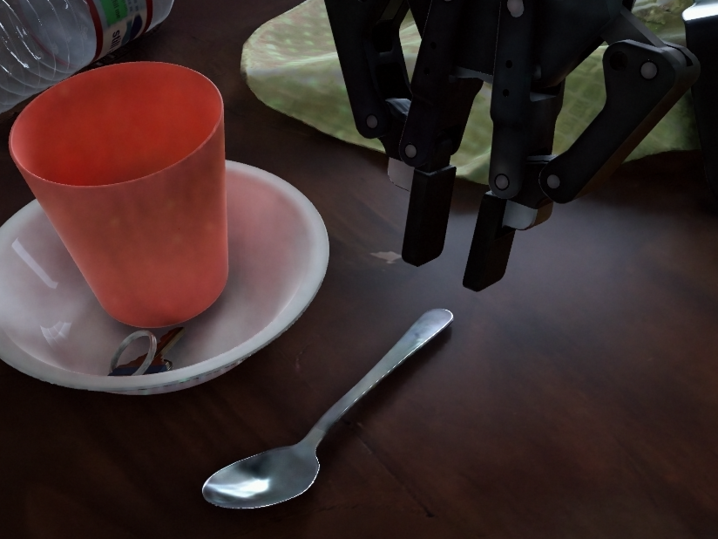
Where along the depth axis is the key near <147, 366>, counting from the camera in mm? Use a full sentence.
The key near <147, 366> is at a depth of 383 millimeters.
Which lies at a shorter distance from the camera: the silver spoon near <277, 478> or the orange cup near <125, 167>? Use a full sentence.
Depth-wise, of the silver spoon near <277, 478> and the orange cup near <125, 167>, the nearer is the silver spoon.
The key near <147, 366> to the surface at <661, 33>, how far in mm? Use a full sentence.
The direct distance between the key near <147, 366> and the surface at <661, 33> works out to 332 millimeters.
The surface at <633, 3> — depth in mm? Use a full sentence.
In this image, the depth of the surface at <633, 3> is roughly 338 millimeters.
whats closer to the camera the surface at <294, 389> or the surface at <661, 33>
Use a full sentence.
In this photo, of the surface at <294, 389> and the surface at <661, 33>, the one closer to the camera is the surface at <294, 389>.
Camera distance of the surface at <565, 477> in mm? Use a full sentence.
The scene depth at the surface at <565, 477> is 368 millimeters.
